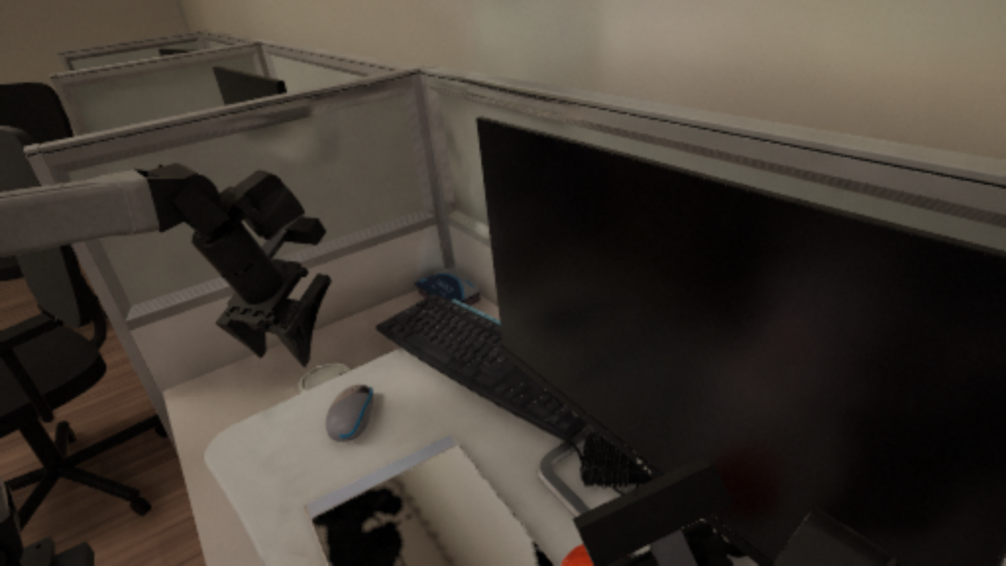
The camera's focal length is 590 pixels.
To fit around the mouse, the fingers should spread 0.06 metres.
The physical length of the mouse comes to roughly 0.09 metres.
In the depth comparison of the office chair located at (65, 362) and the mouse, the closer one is the mouse.
